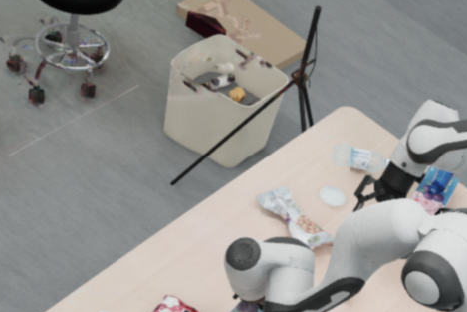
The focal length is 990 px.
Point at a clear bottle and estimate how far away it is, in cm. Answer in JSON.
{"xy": [373, 161], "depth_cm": 273.6}
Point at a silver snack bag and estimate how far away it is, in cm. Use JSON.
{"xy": [273, 200], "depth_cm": 256.7}
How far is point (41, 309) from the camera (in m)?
3.021
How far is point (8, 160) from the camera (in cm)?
336.3
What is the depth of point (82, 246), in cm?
321.6
